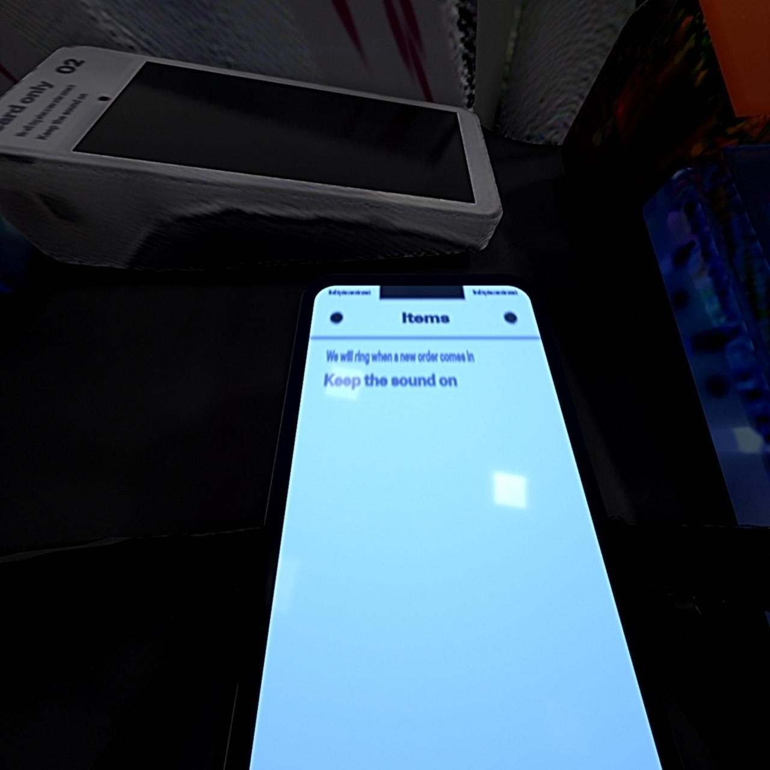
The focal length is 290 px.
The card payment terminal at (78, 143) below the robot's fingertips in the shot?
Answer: no
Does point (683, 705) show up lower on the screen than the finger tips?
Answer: yes
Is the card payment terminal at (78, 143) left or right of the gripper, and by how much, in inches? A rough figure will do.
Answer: left by 4
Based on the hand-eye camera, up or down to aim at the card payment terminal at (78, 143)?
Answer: up
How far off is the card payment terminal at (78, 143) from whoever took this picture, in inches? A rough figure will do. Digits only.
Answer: 3
